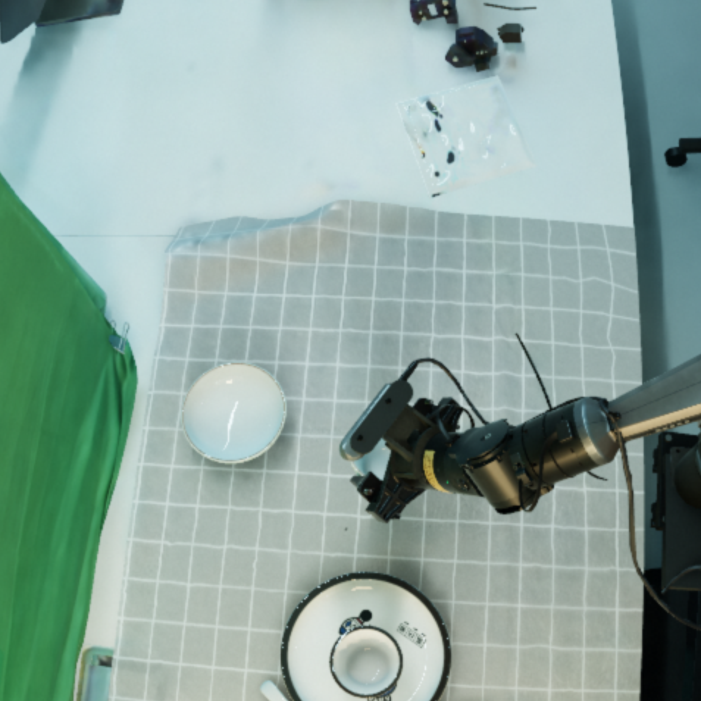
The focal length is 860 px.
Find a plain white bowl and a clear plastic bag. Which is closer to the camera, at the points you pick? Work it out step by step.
Plain white bowl: at (228, 396), depth ≈ 103.9 cm
Clear plastic bag: at (466, 115), depth ≈ 116.0 cm
Comparison: 103.9 < 116.0
Closer: plain white bowl
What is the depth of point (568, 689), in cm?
93.5
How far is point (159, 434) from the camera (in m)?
1.041
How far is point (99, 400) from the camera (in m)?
0.994
